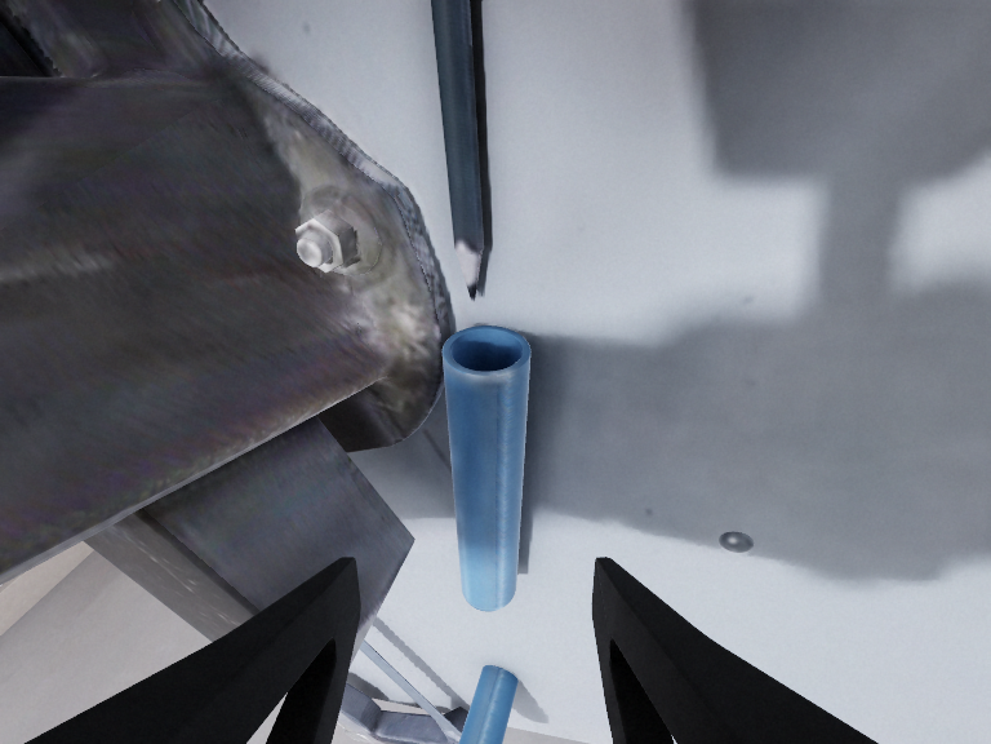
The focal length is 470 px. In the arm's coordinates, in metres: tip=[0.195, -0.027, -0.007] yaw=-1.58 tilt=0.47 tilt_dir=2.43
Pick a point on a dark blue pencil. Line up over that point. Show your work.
Dark blue pencil: pixel (453, 98)
Where the gripper would land: (541, 407)
Offset right in the picture ≈ -0.021 m
Offset up in the picture ≈ 0.080 m
Picture right, in the arm's axes = (cos(yaw), sin(yaw)) = (cos(-1.58), sin(-1.58)) = (-0.009, -1.000)
Picture up, in the arm's axes = (-sin(yaw), cos(yaw)) = (1.000, -0.009)
Move = offset right * picture right + offset up * picture up = -0.021 * (-0.009, -1.000) + 0.080 * (1.000, -0.009) = (0.080, 0.020) m
Goal = tip + move = (0.195, -0.027) + (0.080, 0.020) = (0.275, -0.007) m
Length of the move = sqrt(0.080^2 + 0.020^2) = 0.082 m
Lined up already (within 0.02 m)? 0.082 >= 0.02, so no
